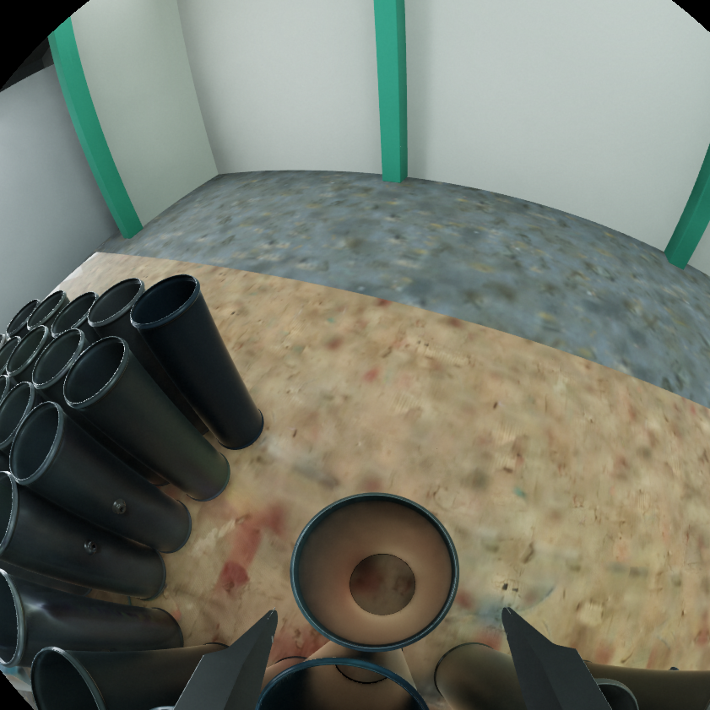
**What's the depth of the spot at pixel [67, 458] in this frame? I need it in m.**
Close to 0.207 metres.

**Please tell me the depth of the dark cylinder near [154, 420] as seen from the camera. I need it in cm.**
It's about 30.1 centimetres away.

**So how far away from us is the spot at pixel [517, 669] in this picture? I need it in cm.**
Maybe 6.0 centimetres.

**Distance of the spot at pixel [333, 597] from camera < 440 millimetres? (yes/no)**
Yes

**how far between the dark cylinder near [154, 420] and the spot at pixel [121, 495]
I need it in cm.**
About 9.5 centimetres apart.

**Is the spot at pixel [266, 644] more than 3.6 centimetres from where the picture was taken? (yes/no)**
Yes

